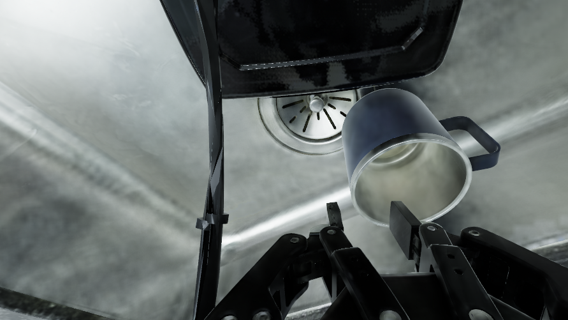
The sideways and vertical offset from the gripper's axis to the blue mug at (401, 158) is 6.3 cm to the right and 1.5 cm up.
Distance from the claw tips to the point at (13, 181) is estimated at 30.9 cm.
My fingers reach the point at (495, 224) once I move 12.7 cm to the right, 2.9 cm down and 3.5 cm forward.
Measured along the approach axis, the fingertips are short of the blue mug at (401, 158) by 10.6 cm.
In the eye-in-hand camera, the up/down gap between the gripper's aim and the point at (342, 161) is 0.6 cm up.
